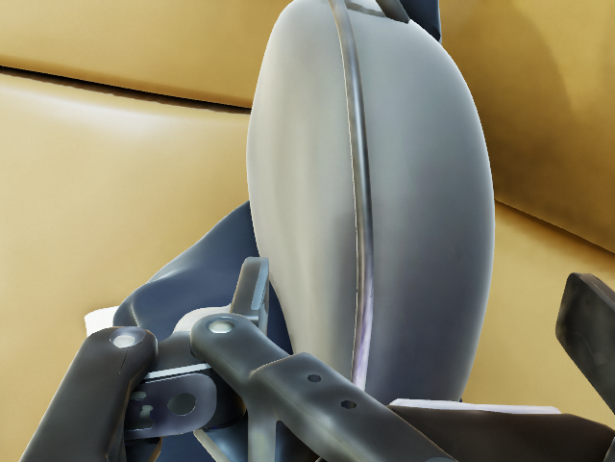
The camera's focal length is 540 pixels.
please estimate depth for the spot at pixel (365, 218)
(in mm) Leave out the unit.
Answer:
162
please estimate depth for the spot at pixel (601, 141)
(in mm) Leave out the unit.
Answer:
224
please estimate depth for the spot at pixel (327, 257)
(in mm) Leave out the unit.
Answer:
184
